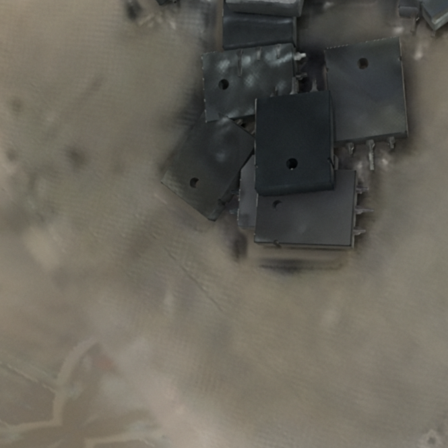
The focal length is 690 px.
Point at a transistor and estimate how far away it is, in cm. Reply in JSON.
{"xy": [324, 221], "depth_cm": 17.8}
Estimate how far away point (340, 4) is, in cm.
18.9
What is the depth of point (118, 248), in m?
0.201
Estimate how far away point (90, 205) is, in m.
0.204
